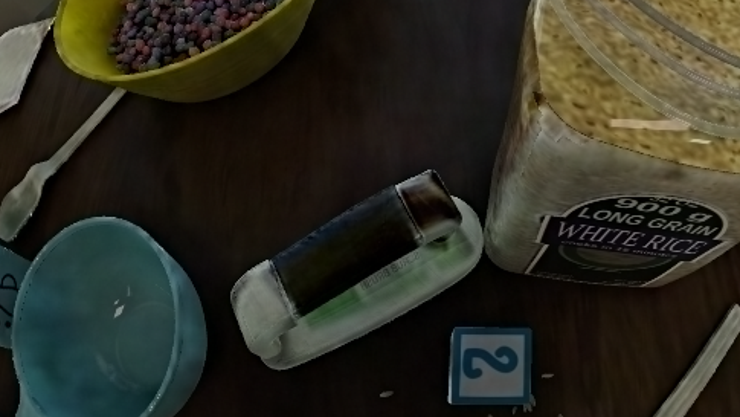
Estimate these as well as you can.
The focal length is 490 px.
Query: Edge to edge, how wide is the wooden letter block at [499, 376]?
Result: 30 mm.
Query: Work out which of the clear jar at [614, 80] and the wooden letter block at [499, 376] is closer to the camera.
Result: The clear jar.
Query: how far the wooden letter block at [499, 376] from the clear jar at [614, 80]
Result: 115 mm.
